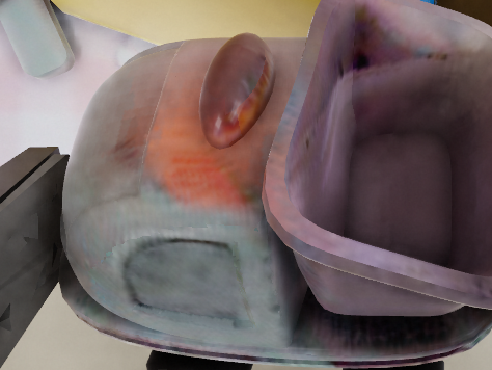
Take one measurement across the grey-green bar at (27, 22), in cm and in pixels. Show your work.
Real size ≈ 2.3 cm
Endpoints: (6, 32), (53, 10)
Size in the image = √((53 - 6)² + (32 - 10)²) = 52 px
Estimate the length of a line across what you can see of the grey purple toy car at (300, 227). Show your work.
Real size ≈ 4.2 cm
Endpoints: (290, 365), (319, 1)
Size in the image = √((319 - 290)² + (365 - 1)²) = 365 px
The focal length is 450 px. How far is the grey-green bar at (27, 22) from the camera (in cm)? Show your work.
Depth = focal length · real size / size in the image = 450 · 2.3 / 52 = 19.9 cm
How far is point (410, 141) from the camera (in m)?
0.067
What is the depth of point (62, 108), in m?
0.214
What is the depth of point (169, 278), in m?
0.050
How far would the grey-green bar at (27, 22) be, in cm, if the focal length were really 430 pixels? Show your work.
Depth = focal length · real size / size in the image = 430 · 2.3 / 52 = 19.0 cm
